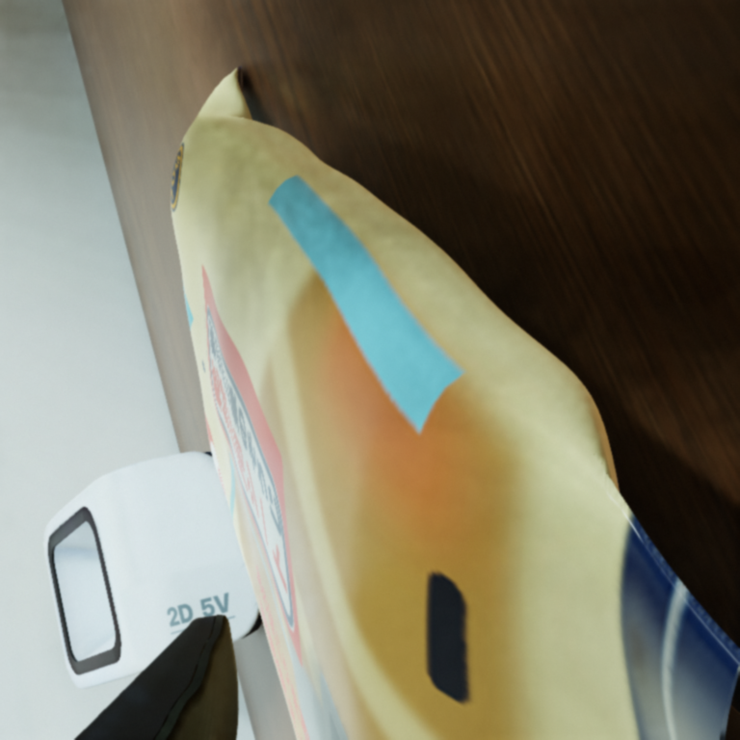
Input: To grab the surface at (208, 333), do I steer left or right?
Output: Left.
Input: Is the pointing axis of your fingers within 30 millimeters of the surface at (457, 84)?
Output: Nope.
Input: How much left-right adjustment before the fingers are lined up with the surface at (645, 505)?
Output: Right 28 millimeters.
Input: End effector frame, image vertical: up or down toward the surface at (645, 505)?
Output: Up.
Input: In the picture from the camera on the wrist, what's the up/down difference between the surface at (208, 333) and the gripper's direction line?
Output: Up 5 millimeters.
Input: Given the gripper's current pointing direction, how far ahead of the fingertips is the surface at (208, 333)?
Output: Roughly 90 millimeters.
Input: Going 100 millimeters along the direction the fingers point: short of the surface at (457, 84) still?
Output: Nope.
